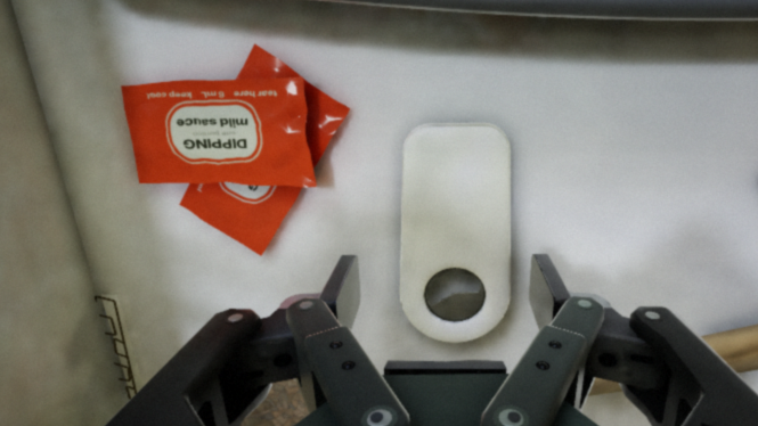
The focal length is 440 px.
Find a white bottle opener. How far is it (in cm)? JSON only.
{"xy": [471, 209], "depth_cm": 18.7}
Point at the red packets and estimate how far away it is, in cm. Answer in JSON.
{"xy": [230, 145], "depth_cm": 17.5}
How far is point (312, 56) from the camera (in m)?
0.17
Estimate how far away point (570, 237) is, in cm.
20.2
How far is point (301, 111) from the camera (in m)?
0.17
